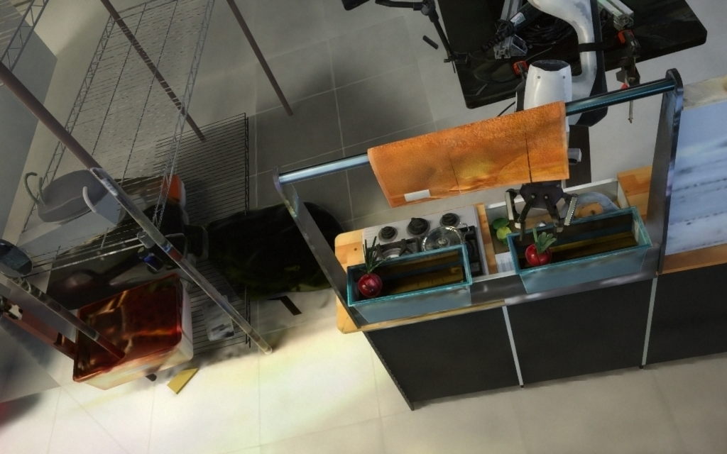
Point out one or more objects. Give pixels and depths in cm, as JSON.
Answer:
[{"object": "orange towel", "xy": [412, 169], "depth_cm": 110.8}, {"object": "red vegetable", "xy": [373, 282], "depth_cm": 135.1}, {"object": "grey faucet", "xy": [610, 205], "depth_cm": 128.3}, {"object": "red radish", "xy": [537, 256], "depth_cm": 127.5}]

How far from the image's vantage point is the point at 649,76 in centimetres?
245.7

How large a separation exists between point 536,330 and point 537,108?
0.720m

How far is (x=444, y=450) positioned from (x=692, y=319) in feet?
2.506

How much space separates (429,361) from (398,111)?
1.370 metres

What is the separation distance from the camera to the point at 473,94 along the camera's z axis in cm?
165.7

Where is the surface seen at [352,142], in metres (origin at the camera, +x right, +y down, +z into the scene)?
(-0.047, -0.359, 2.715)

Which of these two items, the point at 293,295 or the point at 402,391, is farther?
the point at 293,295

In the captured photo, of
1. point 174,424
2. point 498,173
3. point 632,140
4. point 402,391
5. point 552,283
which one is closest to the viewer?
point 498,173

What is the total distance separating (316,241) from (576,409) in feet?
3.279

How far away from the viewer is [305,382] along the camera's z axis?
2101 mm

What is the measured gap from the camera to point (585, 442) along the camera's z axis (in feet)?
5.726

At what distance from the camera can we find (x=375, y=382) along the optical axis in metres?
2.029

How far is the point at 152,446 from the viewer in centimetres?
212.5

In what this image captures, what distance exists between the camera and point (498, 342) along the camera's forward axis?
5.307 ft

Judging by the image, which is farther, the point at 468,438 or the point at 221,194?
the point at 221,194

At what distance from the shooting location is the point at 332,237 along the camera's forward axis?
2.262 m

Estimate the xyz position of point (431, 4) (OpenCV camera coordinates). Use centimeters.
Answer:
(16.6, -54.4, 155.4)
